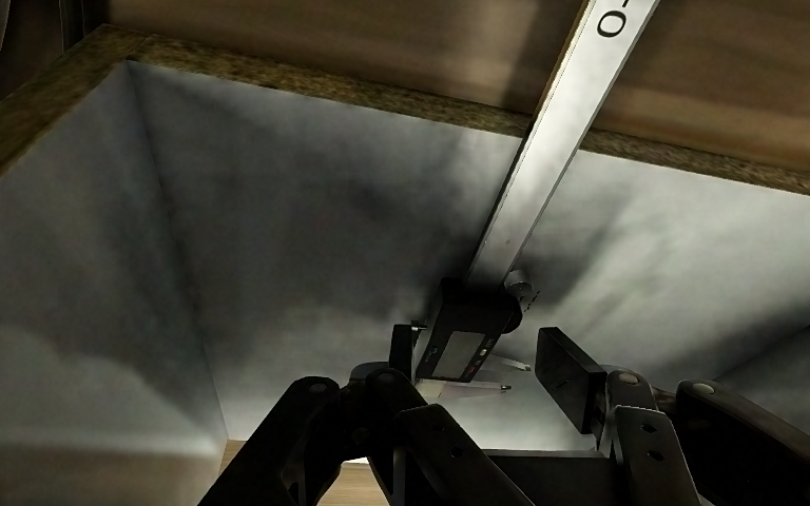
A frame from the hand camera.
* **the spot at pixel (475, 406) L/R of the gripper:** Right
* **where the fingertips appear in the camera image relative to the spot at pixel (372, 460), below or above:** Above
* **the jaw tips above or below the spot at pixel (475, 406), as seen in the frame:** Above
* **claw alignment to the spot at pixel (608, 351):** 0.08 meters to the right, 0.03 meters down
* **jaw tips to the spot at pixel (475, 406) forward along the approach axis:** 0.08 meters
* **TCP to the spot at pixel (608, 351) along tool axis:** 0.04 meters
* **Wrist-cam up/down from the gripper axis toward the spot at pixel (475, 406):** Down
